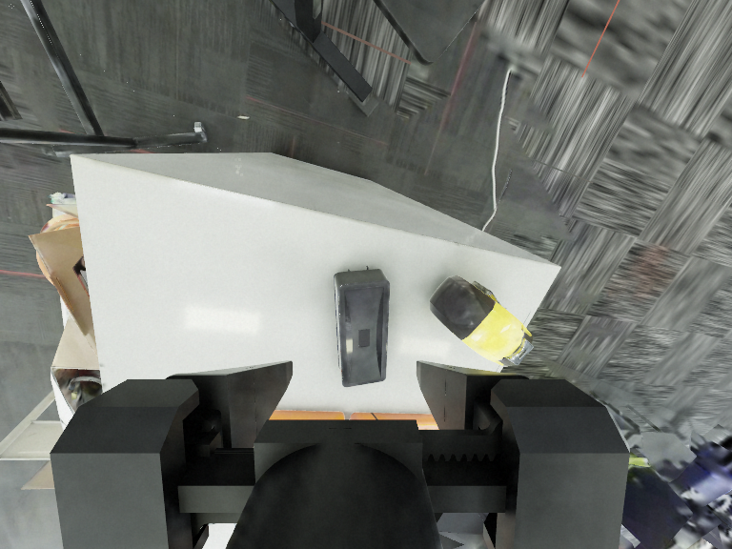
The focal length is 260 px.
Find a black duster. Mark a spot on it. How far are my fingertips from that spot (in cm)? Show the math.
Where the fingertips would meet: at (354, 366), depth ≈ 18.2 cm
Black duster: at (363, 355), depth ≈ 26.6 cm
Forward = object depth - fingertip depth = 26.6 - 18.2 = 8.4 cm
Right of the fingertips ≈ 0.5 cm
Down from the fingertips ≈ 1.9 cm
Distance = sqrt(forward^2 + right^2 + down^2) = sqrt(8.4^2 + 0.5^2 + 1.9^2) = 8.6 cm
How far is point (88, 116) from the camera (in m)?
0.76
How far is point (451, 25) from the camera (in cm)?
36.3
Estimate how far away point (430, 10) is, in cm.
35.1
